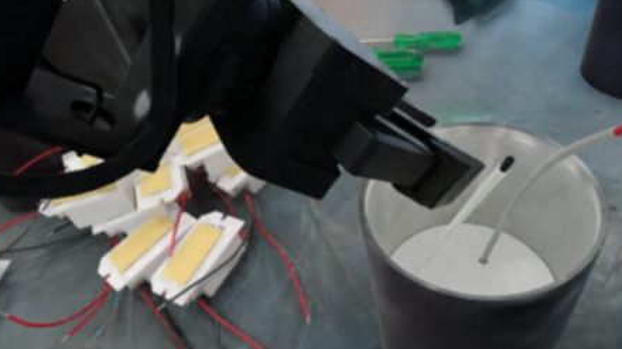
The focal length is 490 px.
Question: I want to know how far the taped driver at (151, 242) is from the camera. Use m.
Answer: 0.421

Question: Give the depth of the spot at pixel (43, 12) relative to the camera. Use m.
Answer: 0.141

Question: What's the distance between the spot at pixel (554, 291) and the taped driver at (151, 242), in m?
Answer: 0.331

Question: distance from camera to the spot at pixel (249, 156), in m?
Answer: 0.165

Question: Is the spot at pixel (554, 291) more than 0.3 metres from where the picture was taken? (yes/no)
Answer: no

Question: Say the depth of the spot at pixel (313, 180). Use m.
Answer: 0.179

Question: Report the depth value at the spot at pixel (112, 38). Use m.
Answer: 0.539

